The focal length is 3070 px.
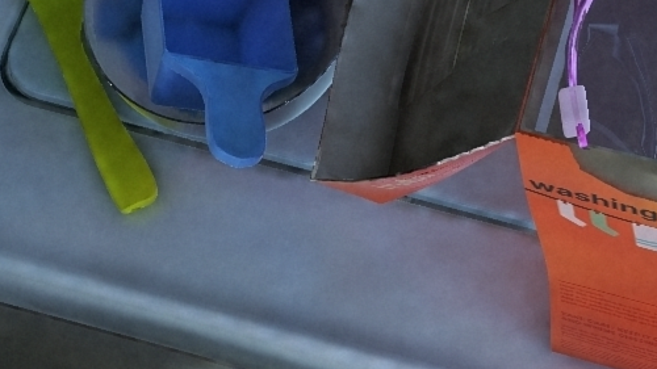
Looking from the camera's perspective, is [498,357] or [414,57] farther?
[498,357]

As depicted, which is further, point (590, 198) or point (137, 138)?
point (137, 138)

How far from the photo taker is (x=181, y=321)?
1.339 metres

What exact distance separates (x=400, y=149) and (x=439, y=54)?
40mm

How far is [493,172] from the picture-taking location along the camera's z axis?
4.400ft

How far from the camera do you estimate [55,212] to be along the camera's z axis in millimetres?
1366

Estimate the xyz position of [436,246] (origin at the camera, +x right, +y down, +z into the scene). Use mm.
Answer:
(47, 27, 1330)

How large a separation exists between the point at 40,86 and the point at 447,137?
0.294 m

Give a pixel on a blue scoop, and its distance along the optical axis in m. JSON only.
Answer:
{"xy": [201, 54], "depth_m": 1.370}

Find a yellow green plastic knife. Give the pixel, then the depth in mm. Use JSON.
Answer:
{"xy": [59, 19], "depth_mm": 1405}

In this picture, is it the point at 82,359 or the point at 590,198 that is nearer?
the point at 590,198

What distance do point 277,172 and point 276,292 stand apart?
59 mm

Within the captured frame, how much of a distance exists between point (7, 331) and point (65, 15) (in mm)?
150

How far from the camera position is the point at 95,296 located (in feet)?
4.426

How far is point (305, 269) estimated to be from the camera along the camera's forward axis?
1.335 m

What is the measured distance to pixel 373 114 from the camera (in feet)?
3.925

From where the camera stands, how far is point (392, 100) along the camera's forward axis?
1202 millimetres

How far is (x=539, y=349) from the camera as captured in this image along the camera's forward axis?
1301 mm

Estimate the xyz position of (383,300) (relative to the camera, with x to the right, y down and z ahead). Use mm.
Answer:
(23, 50, 1322)
